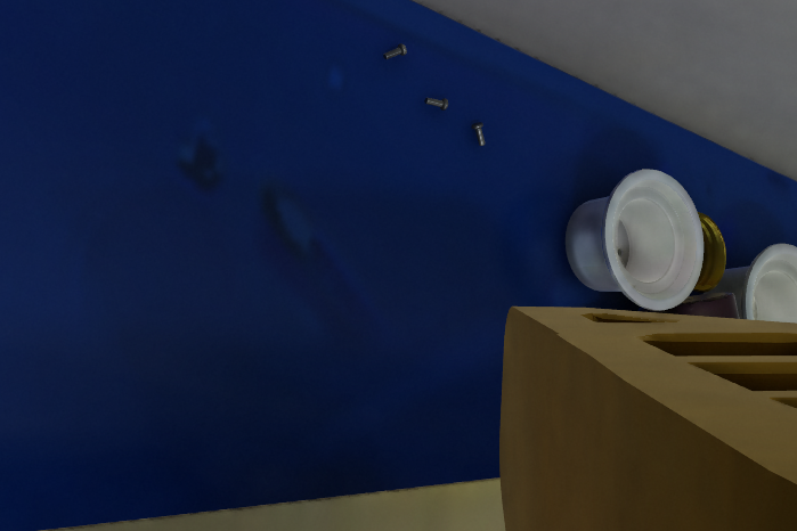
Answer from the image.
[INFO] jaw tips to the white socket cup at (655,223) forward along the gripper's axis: 36 centimeters
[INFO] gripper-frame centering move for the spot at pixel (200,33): left by 2 centimeters; down by 7 centimeters
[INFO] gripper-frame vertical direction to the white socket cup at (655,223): down
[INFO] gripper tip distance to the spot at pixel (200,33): 32 centimeters
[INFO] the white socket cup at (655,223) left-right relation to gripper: right
